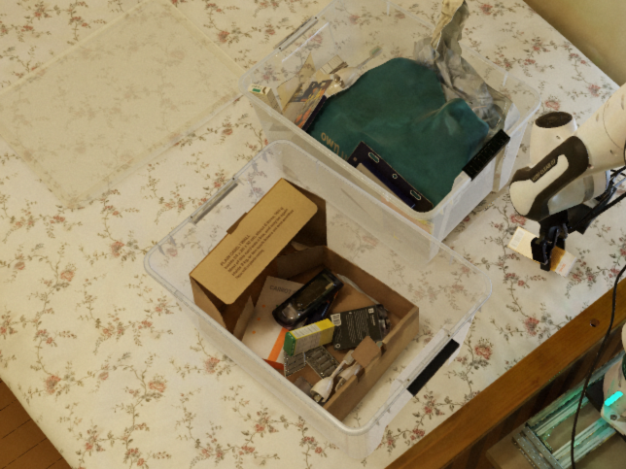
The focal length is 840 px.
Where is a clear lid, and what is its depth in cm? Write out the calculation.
Position in the image: (86, 102)
Endpoints: (24, 160), (206, 36)
Size in the image = sqrt((206 - 24)^2 + (160 - 36)^2) = 220 px
Real size ≈ 54.2 cm
Distance from the camera = focal length * real size / size in the image = 840 * 54.2 / 220 = 206.9 cm
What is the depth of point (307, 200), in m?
1.647
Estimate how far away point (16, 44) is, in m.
2.095
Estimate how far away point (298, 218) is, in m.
1.631
